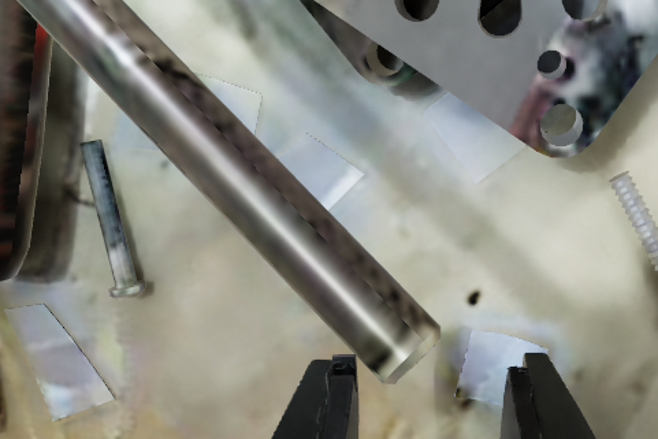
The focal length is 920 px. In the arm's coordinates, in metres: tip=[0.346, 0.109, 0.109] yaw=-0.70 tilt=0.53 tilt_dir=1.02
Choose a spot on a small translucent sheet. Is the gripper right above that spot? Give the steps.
Small translucent sheet: at (56, 375)
Going straight down, the gripper lands at: (452, 273)
Error right in the image ≈ -0.074 m
Error up in the image ≈ -0.021 m
Image right, in the arm's axes = (cos(yaw), sin(yaw)) = (cos(-0.70), sin(-0.70)) = (0.765, -0.644)
Image up, in the arm's axes = (-sin(yaw), cos(yaw)) = (0.644, 0.765)
Move = error right × image right + error up × image up = -0.074 × (0.765, -0.644) + (-0.021) × (0.644, 0.765) = (-0.070, 0.032) m
Goal = tip + move = (0.346, 0.109) + (-0.070, 0.032) = (0.276, 0.141) m
Length of the move = √((-0.070)² + 0.032²) = 0.077 m
Lined up (within 0.02 m)? 0.077 ≥ 0.02, so no
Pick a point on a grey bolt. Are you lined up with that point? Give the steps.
Grey bolt: at (623, 186)
Going straight down, the gripper lands at: (452, 273)
Error right in the image ≈ 0.028 m
Error up in the image ≈ 0.016 m
Image right, in the arm's axes = (cos(yaw), sin(yaw)) = (cos(-0.70), sin(-0.70)) = (0.765, -0.644)
Image up, in the arm's axes = (-sin(yaw), cos(yaw)) = (0.644, 0.765)
Move = error right × image right + error up × image up = 0.028 × (0.765, -0.644) + 0.016 × (0.644, 0.765) = (0.032, -0.006) m
Goal = tip + move = (0.346, 0.109) + (0.032, -0.006) = (0.378, 0.103) m
Length of the move = √(0.032² + (-0.006)²) = 0.033 m
Lined up (within 0.02 m)? 0.033 ≥ 0.02, so no
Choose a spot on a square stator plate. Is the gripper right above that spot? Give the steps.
Square stator plate: at (508, 78)
Going straight down, the gripper lands at: (452, 273)
Error right in the image ≈ 0.009 m
Error up in the image ≈ 0.035 m
Image right, in the arm's axes = (cos(yaw), sin(yaw)) = (cos(-0.70), sin(-0.70)) = (0.765, -0.644)
Image up, in the arm's axes = (-sin(yaw), cos(yaw)) = (0.644, 0.765)
Move = error right × image right + error up × image up = 0.009 × (0.765, -0.644) + 0.035 × (0.644, 0.765) = (0.029, 0.021) m
Goal = tip + move = (0.346, 0.109) + (0.029, 0.021) = (0.375, 0.130) m
Length of the move = √(0.029² + 0.021²) = 0.036 m
Lined up (within 0.02 m)? 0.036 ≥ 0.02, so no
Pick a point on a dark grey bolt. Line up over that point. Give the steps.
Dark grey bolt: at (121, 287)
Going straight down, the gripper lands at: (452, 273)
Error right in the image ≈ -0.058 m
Error up in the image ≈ -0.003 m
Image right, in the arm's axes = (cos(yaw), sin(yaw)) = (cos(-0.70), sin(-0.70)) = (0.765, -0.644)
Image up, in the arm's axes = (-sin(yaw), cos(yaw)) = (0.644, 0.765)
Move = error right × image right + error up × image up = -0.058 × (0.765, -0.644) + (-0.003) × (0.644, 0.765) = (-0.046, 0.035) m
Goal = tip + move = (0.346, 0.109) + (-0.046, 0.035) = (0.300, 0.144) m
Length of the move = √((-0.046)² + 0.035²) = 0.058 m
Lined up before moving (within 0.02 m)? 0.058 ≥ 0.02, so no
